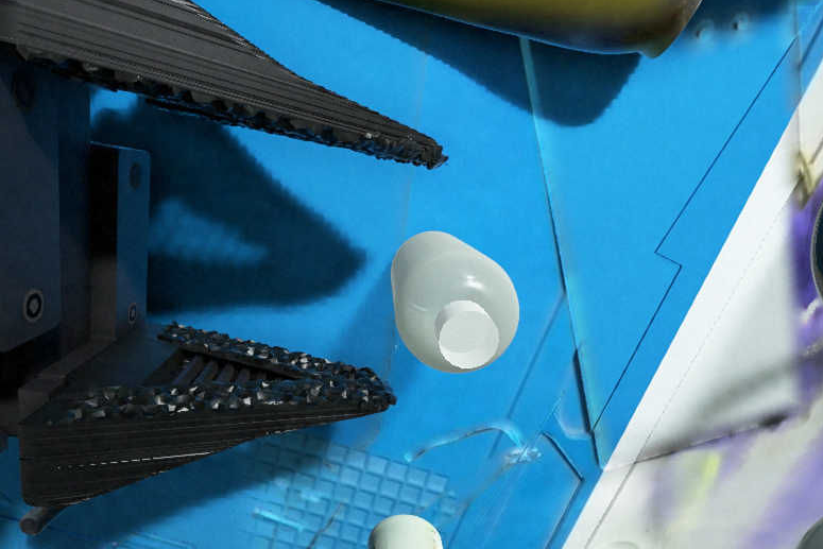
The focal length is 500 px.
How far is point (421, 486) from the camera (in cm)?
18.7
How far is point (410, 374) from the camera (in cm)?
17.4
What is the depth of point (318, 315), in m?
0.167
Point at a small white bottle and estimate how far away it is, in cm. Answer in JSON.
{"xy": [445, 332], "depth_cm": 9.0}
